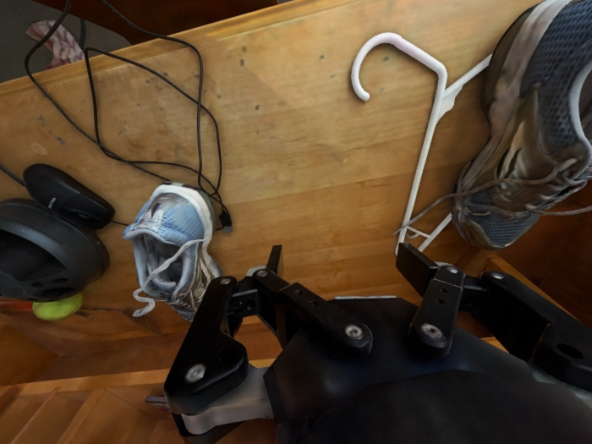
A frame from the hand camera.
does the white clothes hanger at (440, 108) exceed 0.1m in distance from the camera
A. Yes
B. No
A.
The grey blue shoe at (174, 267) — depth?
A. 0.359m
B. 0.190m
A.
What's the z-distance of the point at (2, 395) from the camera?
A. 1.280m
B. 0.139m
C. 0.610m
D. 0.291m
D.
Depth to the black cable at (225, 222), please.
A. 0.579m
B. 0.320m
B.
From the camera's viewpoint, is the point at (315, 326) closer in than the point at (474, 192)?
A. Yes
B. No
A.
